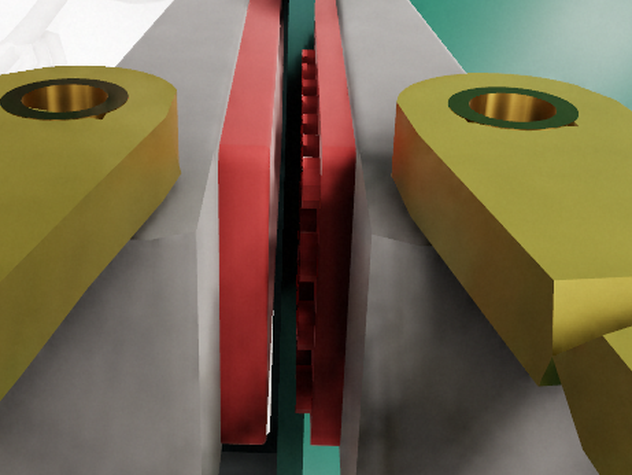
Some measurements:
In this image, the depth of the surface at (258, 287) is roughly 0.058 metres.
The surface at (407, 81) is at a depth of 0.064 metres.
Measured in 3D, the distance from the surface at (188, 450) to the surface at (407, 81) is 0.029 metres.
From where the picture was taken, the surface at (505, 132) is about 0.042 metres away.
Between the surface at (258, 287) and the surface at (505, 132), the distance is 0.021 metres.
